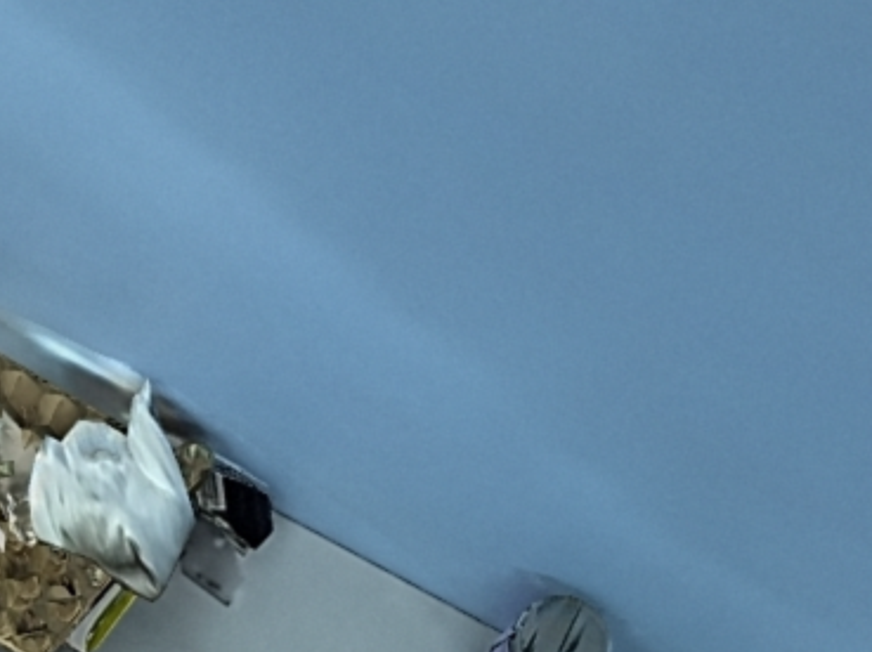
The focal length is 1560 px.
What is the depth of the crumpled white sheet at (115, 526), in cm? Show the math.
Real span ≈ 19.2 cm
Edge pixels: (78, 420), (140, 597)
Span in pixels = √((140 - 78)² + (597 - 420)²) = 188 px
Distance = focal length × real span / span in pixels = 1560 × 19.2 / 188 = 159.3 cm
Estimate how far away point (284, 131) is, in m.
1.068
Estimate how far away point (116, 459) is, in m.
1.587
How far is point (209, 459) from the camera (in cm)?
165.7
